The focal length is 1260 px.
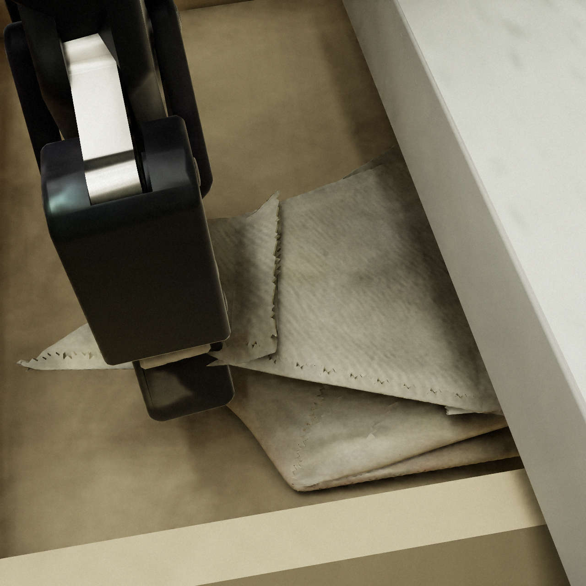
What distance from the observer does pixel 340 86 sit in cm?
49.4

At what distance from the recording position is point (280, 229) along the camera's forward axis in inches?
13.03

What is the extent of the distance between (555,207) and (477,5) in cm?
5.6

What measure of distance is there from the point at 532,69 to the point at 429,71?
1.6 centimetres

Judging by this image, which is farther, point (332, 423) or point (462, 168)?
point (332, 423)

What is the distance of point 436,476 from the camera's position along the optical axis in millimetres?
341

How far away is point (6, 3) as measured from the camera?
271 mm

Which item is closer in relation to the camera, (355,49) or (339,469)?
(339,469)

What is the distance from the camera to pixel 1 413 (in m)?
0.37

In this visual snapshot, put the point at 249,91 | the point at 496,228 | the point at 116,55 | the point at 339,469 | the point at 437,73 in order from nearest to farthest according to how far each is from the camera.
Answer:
the point at 496,228 < the point at 437,73 < the point at 116,55 < the point at 339,469 < the point at 249,91

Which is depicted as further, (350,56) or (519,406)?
(350,56)

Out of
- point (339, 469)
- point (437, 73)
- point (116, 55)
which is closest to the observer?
point (437, 73)

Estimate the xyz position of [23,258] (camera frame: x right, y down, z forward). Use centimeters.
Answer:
(-9.1, -1.2, 42.8)

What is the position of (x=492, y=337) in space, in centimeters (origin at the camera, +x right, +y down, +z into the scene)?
(2.8, 0.6, 17.8)

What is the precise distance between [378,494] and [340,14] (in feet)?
1.19

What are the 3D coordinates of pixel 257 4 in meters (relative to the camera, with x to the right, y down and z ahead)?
(-0.015, -0.126, 0.551)

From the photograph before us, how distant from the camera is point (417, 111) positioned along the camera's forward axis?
20.7 centimetres

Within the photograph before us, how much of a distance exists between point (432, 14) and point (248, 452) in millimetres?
175

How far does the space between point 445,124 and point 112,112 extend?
6.9 centimetres

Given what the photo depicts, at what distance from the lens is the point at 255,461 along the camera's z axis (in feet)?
1.15

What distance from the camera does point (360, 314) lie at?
32.0 centimetres

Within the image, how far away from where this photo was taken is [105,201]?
219mm

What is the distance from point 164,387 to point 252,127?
19.2 centimetres
